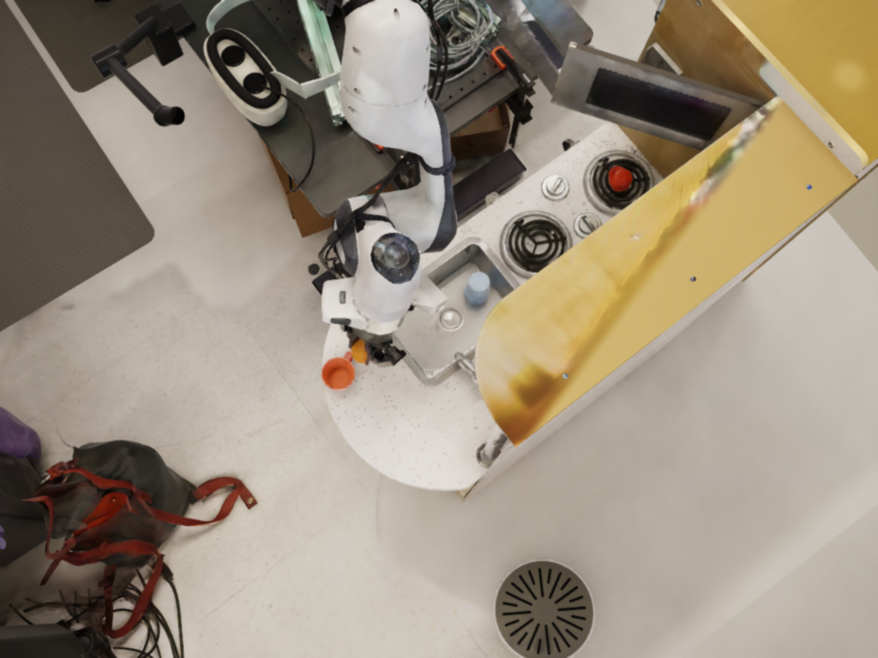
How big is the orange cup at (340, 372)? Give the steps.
True size ≈ 5.8 cm
Edge pixels: (322, 380), (353, 367)
Size in the image = sqrt((353 - 322)^2 + (380 - 367)^2) = 34 px
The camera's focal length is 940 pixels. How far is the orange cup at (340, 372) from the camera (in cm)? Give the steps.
Depth = focal length * true size / size in the image = 940 * 5.8 / 34 = 160.4 cm
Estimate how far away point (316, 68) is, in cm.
162.2
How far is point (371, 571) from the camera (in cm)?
211.6
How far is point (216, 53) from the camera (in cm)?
156.3
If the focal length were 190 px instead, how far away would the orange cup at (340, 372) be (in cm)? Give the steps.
Depth = focal length * true size / size in the image = 190 * 5.8 / 34 = 32.4 cm
